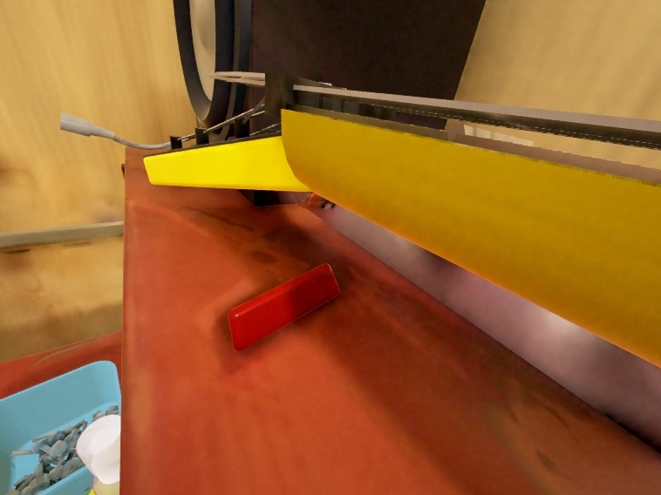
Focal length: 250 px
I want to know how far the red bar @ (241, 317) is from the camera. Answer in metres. 0.067 m
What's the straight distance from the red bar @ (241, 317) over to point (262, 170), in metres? 0.041 m
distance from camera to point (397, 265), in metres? 0.125 m
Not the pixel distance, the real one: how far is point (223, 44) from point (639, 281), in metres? 0.188 m
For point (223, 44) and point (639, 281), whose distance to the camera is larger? Point (223, 44)
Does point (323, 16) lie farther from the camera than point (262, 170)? Yes
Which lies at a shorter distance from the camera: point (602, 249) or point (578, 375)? Point (602, 249)
